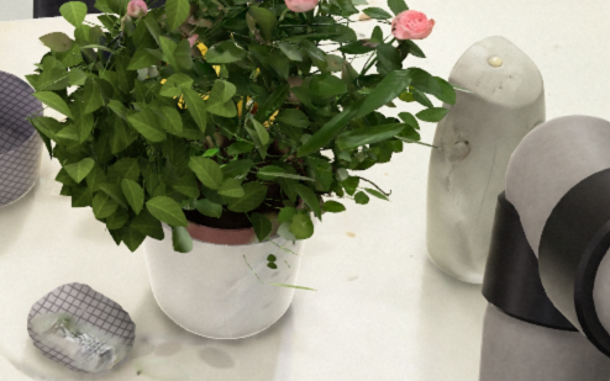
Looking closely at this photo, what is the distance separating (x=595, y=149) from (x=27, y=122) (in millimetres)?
833

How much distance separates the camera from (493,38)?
2212 mm

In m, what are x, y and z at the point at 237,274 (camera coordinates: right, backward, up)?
(-0.050, -2.182, -0.062)

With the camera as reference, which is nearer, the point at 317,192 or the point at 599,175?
the point at 599,175

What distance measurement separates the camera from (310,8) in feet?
6.714

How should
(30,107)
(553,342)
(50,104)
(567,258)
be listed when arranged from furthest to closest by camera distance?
(30,107) → (50,104) → (553,342) → (567,258)

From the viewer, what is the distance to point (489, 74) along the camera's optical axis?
2181 millimetres

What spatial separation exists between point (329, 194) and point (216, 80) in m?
0.160

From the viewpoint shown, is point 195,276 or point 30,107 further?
point 30,107

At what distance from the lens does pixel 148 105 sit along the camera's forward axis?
202.6 centimetres

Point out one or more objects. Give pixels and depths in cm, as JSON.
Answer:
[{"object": "pink rose plant", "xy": [208, 165], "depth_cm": 203.0}]

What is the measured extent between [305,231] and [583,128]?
501mm

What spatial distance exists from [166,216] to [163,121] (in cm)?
6.6

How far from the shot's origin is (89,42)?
7.140ft

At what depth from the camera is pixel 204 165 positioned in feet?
6.657

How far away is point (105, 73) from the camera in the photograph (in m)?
2.079

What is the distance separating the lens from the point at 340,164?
213.7cm

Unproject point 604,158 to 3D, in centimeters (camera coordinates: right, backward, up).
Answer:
(16.5, -161.9, 1.8)
